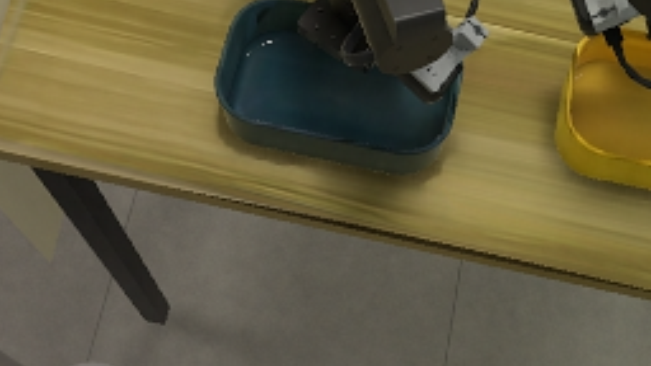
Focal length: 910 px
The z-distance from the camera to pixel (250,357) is 1.54 m.
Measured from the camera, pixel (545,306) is 1.57 m away.
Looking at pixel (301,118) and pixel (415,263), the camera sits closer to pixel (301,118).
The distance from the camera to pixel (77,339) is 1.55 m.
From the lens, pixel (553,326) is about 1.56 m away.
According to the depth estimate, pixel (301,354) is 1.54 m from the camera.
